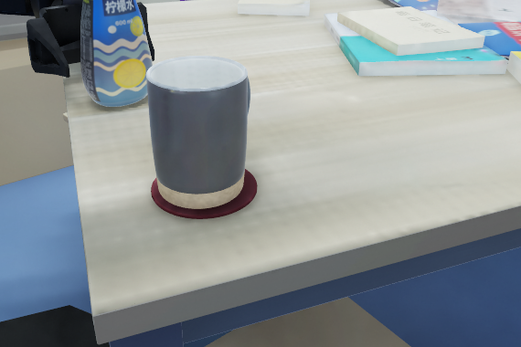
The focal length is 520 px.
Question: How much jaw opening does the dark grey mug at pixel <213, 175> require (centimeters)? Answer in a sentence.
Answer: The physical width of the dark grey mug at pixel <213, 175> comes out to 7.6 centimetres.

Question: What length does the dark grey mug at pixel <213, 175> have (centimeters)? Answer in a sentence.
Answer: Based on the photo, the length of the dark grey mug at pixel <213, 175> is estimated at 12.8 centimetres.

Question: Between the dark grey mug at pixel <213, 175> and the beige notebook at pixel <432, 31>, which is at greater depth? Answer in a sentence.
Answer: As for the dark grey mug at pixel <213, 175> and the beige notebook at pixel <432, 31>, the farther away is the beige notebook.

